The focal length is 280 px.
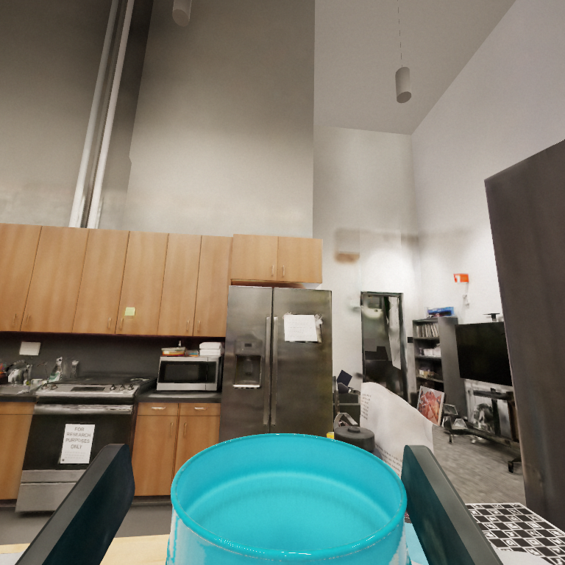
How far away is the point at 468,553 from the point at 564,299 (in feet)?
2.967

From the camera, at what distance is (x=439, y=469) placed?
3.00 inches

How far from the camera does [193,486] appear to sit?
0.334 feet

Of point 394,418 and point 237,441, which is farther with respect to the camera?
point 394,418

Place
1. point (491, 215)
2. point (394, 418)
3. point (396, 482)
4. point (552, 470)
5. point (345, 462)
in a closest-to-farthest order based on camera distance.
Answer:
point (396, 482), point (345, 462), point (394, 418), point (552, 470), point (491, 215)

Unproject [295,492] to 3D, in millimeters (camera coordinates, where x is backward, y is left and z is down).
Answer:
(-123, -6, 92)

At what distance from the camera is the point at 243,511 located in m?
0.117

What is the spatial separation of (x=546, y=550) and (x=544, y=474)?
0.456 m

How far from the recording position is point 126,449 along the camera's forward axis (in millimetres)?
86

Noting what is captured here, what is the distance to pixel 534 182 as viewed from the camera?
769 mm

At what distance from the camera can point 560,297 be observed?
0.692 metres

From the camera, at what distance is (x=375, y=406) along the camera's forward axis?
53.1 cm

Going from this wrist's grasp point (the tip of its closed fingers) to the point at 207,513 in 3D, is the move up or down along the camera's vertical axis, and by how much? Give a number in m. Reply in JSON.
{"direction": "down", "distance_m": 0.031}

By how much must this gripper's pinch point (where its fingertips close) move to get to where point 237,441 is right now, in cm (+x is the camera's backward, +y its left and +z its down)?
(-2.0, 1.5, 1.3)

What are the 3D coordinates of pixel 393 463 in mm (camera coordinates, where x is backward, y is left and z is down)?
(-456, -180, 293)

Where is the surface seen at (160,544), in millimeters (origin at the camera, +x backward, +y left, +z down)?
(-503, 218, 468)

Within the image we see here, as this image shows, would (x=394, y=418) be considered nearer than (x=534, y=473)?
Yes

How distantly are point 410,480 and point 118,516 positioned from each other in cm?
8.6

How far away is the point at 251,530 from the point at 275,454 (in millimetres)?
29

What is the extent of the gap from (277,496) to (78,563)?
78 millimetres

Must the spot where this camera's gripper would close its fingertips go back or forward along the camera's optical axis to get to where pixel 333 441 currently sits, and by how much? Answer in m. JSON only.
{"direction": "forward", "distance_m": 0.020}

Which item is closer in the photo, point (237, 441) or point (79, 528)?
point (79, 528)

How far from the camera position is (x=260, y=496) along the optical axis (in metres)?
0.121

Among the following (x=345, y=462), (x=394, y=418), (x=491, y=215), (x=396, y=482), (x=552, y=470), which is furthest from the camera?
(x=491, y=215)

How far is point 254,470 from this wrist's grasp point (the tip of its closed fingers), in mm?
35

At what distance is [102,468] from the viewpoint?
76mm
